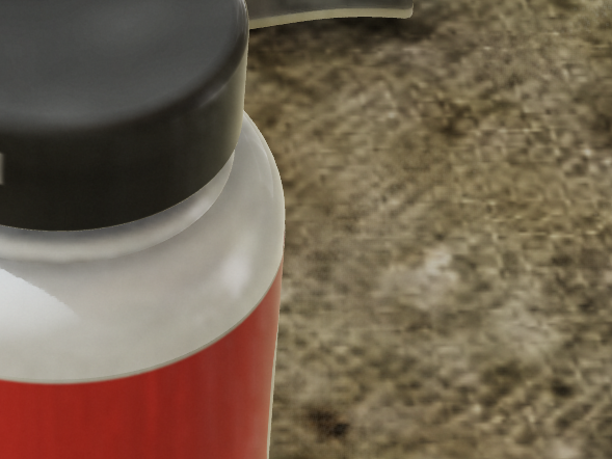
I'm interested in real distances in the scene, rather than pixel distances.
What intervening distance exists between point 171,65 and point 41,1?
0.056 feet

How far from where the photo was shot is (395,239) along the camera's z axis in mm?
648

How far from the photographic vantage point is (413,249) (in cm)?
64.7

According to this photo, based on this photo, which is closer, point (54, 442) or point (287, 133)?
point (54, 442)

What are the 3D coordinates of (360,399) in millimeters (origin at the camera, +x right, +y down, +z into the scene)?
(7, 22, 624)

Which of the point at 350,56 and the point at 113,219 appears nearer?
the point at 113,219

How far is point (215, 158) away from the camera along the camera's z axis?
51.1cm

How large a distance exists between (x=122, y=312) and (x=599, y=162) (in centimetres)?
16.5

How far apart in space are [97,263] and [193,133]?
18mm

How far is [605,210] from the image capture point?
2.149 ft

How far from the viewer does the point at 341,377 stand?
627 mm

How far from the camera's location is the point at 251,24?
671 millimetres

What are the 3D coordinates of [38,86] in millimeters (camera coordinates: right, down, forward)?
(-27, -15, 501)

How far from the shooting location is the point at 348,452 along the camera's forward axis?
2.022 ft

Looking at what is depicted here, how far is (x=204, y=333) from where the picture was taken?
1.693 feet

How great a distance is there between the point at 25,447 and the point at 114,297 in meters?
0.020

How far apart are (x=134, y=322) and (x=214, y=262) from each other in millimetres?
11

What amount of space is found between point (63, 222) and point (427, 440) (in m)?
0.124

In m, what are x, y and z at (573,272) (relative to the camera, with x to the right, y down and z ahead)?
(0.035, 0.006, 0.645)

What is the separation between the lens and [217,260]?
51.5 cm
